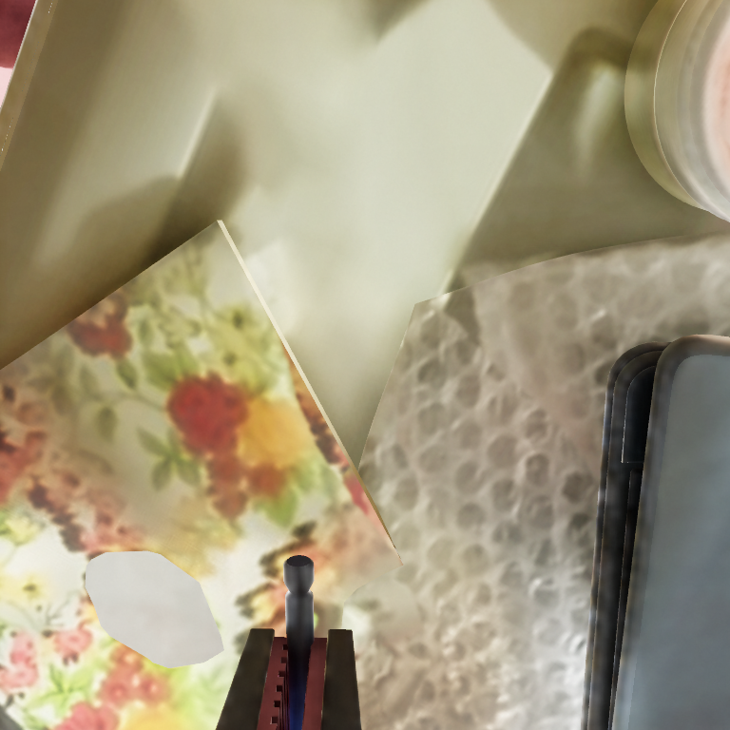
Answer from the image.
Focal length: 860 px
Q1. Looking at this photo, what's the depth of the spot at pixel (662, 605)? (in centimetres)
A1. 14.9 centimetres

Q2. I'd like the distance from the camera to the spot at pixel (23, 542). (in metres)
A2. 0.174 metres

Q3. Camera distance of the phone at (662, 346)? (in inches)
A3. 5.8 inches

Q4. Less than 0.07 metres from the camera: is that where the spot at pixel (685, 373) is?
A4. nope

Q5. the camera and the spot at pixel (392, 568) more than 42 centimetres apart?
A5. nope

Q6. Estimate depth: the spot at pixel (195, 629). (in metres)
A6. 0.183 metres

